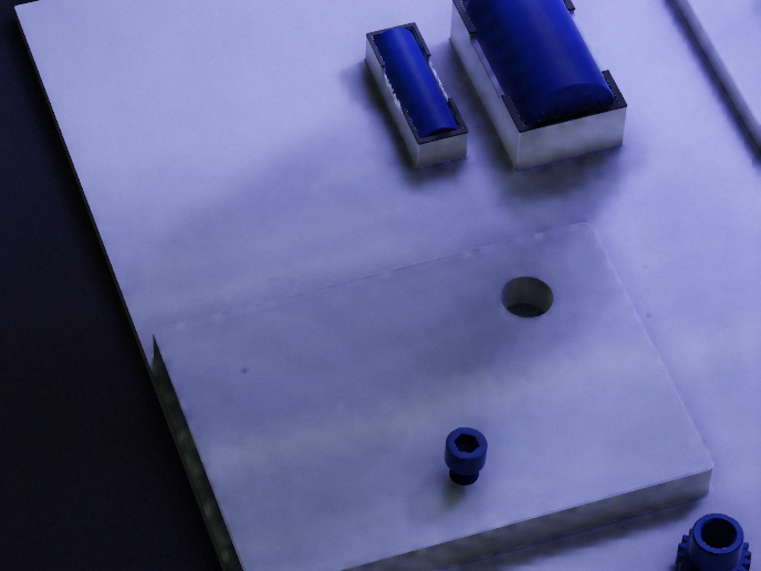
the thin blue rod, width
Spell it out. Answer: fourteen millimetres
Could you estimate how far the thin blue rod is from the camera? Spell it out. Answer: one thousand seventy-seven millimetres
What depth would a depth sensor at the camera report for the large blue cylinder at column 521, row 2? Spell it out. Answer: one thousand eighty millimetres
